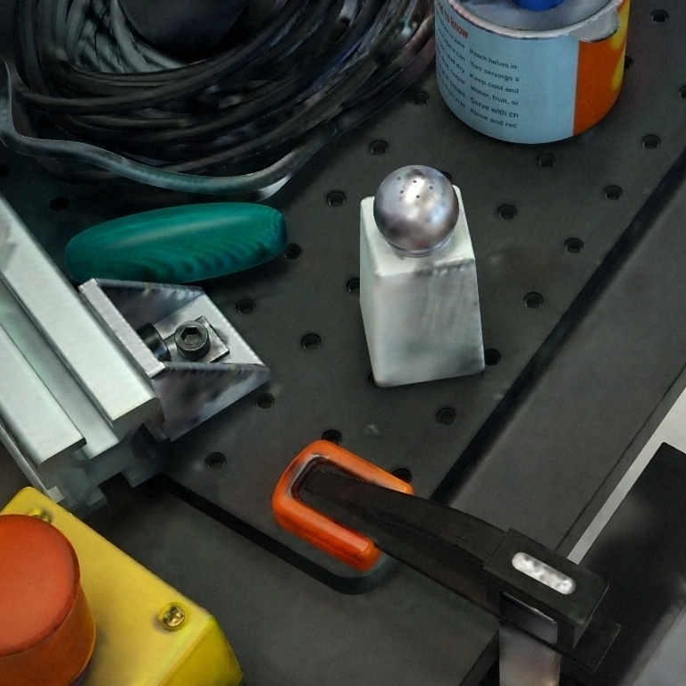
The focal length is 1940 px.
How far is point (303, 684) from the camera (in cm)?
56.0
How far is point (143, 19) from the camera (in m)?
0.654
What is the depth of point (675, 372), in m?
0.617
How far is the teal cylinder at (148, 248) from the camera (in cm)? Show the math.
Actual span ≈ 7.0 cm
Endpoints: (65, 261), (287, 229)
Apparent span = √((287 - 65)² + (261 - 229)²) = 224 px
Distance = focal length × actual span / apparent span = 1940 × 7.0 / 224 = 60.6 cm
